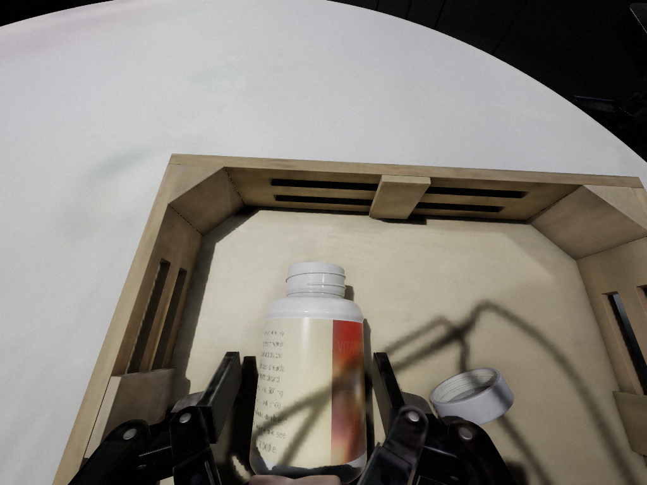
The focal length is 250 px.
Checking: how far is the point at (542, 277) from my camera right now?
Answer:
0.183 m.
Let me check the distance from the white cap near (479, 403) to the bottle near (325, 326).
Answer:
0.082 m.
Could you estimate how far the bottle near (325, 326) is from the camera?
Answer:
0.117 m.
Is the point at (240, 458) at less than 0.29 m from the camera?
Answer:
Yes.
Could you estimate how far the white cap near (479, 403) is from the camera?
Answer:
0.120 m.
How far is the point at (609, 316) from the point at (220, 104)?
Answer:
0.355 m.
